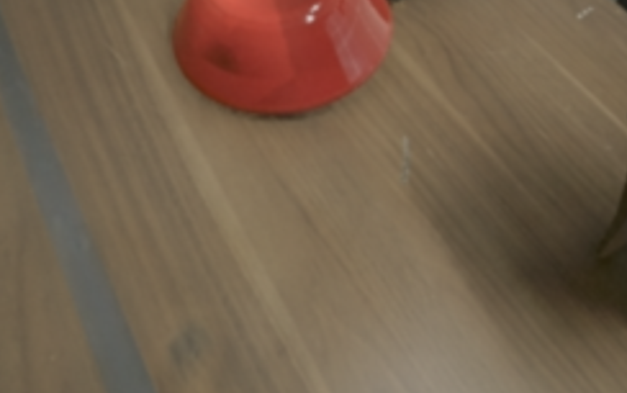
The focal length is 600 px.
Camera-to-spot at pixel (104, 273) range? Answer in a sentence. -> The spot at pixel (104, 273) sits about 13.3 in away.
The spot at pixel (178, 88) is further than the spot at pixel (335, 322) by how much? Tell me briefly. -> 3.2 in, approximately.
Say which is more distant from the camera: the red bowl located at (271, 6) or the spot at pixel (546, 1). Answer in a sentence. -> The spot at pixel (546, 1) is deeper.
Between the spot at pixel (407, 193) and the spot at pixel (196, 335), which is at greater depth? Answer in a sentence. -> I think the spot at pixel (407, 193).
Can you tell how far the spot at pixel (445, 253) is from the camera? Answer in a sentence. -> It's roughly 14.1 in from the lens.
